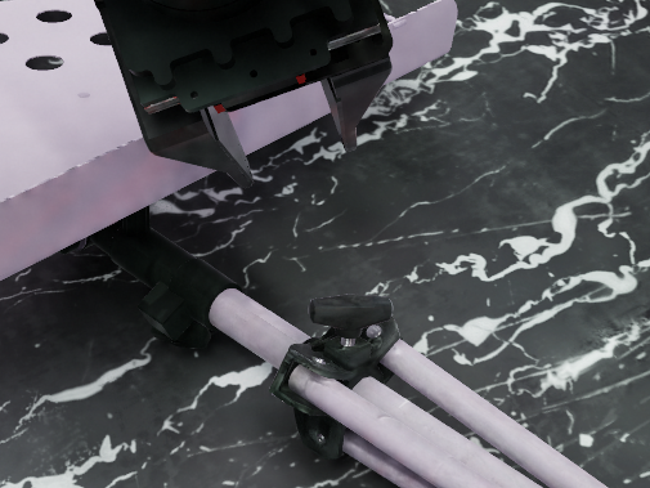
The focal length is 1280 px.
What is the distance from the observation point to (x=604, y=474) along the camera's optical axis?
1.775 ft

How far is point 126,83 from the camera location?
17.36 inches

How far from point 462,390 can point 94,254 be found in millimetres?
221

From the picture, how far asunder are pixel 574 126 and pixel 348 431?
25.5cm

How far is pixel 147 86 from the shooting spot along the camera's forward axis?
417mm

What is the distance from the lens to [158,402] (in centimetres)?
57.6

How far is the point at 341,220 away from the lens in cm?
65.6

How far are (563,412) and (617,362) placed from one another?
0.133 ft

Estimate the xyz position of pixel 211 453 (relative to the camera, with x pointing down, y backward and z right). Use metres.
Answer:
(0.091, -0.555, -0.049)

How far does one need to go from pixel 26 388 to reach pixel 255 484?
0.118 m

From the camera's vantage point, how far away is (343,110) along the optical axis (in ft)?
1.498

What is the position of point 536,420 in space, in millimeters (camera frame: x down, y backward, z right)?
(78, -563, 94)

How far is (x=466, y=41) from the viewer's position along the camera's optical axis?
761 millimetres

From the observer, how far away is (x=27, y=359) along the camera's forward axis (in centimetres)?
59.6

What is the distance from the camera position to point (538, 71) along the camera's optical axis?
740 mm

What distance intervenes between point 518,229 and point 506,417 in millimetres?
170

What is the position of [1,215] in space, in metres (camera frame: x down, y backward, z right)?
(-0.010, -0.487, -0.119)

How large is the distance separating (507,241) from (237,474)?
18.9 cm
